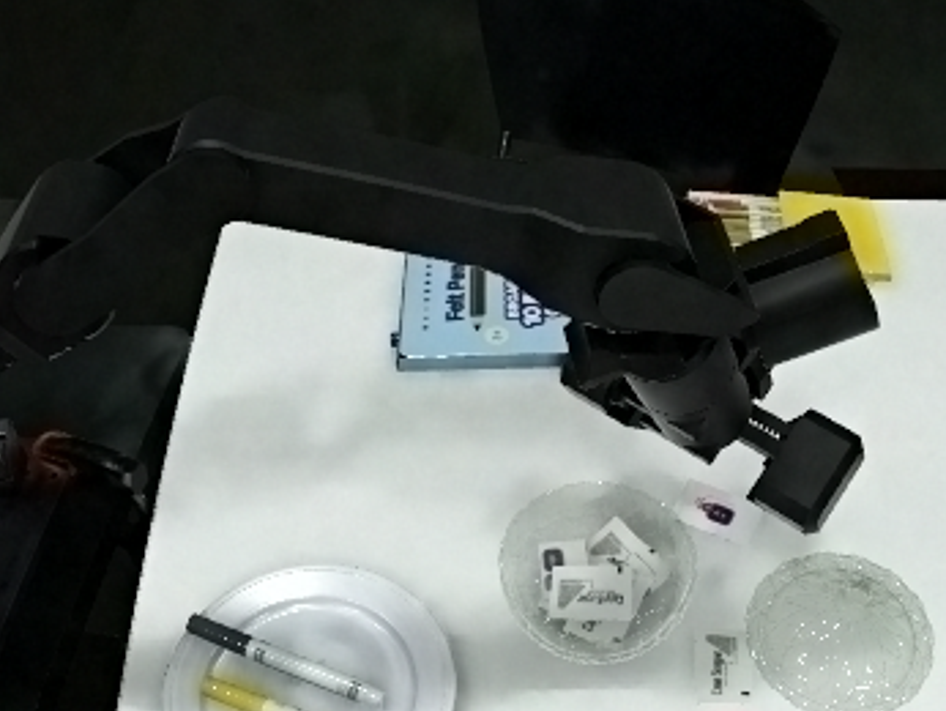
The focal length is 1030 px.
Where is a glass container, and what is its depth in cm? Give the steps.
Pixel: (583, 510)
Endpoints: (501, 572), (697, 572)
Apparent span = 697 - 501 = 196 px
Real span ~ 12.2 cm
Depth = focal length * real span / apparent span = 1030 * 12.2 / 196 = 64.1 cm
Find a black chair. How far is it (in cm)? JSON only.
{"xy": [714, 64], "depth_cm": 128.1}
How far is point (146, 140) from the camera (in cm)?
42.4
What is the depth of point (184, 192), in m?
0.388
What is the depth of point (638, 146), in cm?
139.6
